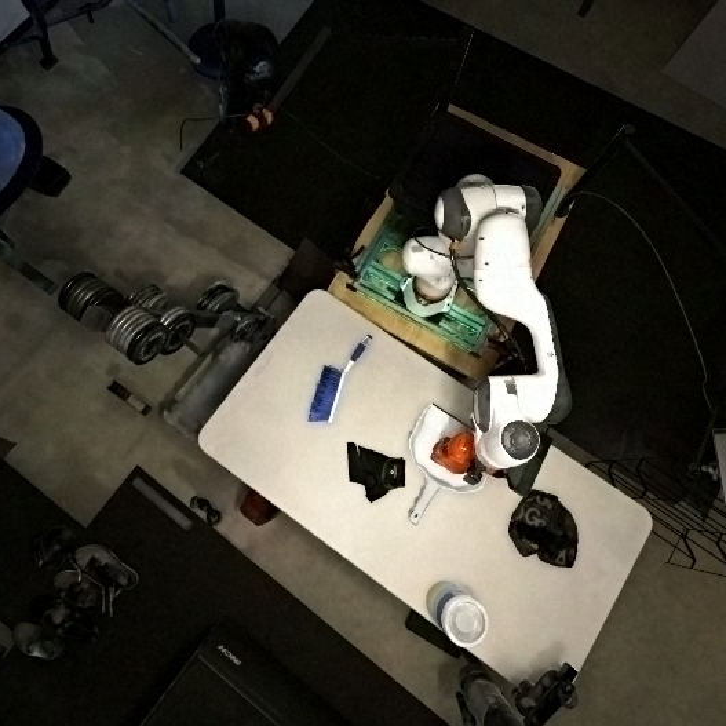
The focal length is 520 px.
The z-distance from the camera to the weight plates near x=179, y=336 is 5.3 ft.
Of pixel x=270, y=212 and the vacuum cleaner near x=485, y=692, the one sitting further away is pixel x=270, y=212.
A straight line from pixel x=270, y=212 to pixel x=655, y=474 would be 7.2 ft long.
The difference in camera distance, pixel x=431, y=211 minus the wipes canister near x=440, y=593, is 0.9 ft.
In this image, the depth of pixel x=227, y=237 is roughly 8.4 ft.
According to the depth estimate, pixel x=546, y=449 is 3.8 ft from the camera.
